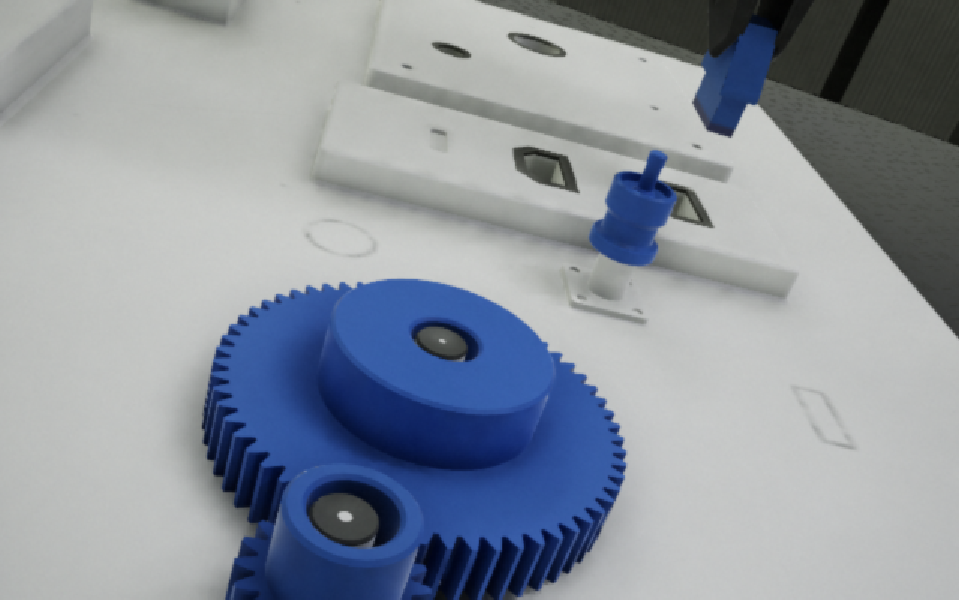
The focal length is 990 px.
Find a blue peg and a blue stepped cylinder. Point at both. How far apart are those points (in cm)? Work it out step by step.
Blue peg: pixel (755, 51), depth ~ 22.8 cm
Blue stepped cylinder: pixel (633, 218), depth ~ 19.8 cm
Gap across the image ~ 5.2 cm
Depth gap = 22.8 - 19.8 = 3.0 cm
Straight-line distance = sqrt(gap across the image**2 + depth gap**2) = sqrt(5.2**2 + 3.0**2) = 6.0 cm
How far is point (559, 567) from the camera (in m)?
0.133
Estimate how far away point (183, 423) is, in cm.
14.0
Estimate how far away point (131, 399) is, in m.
0.141
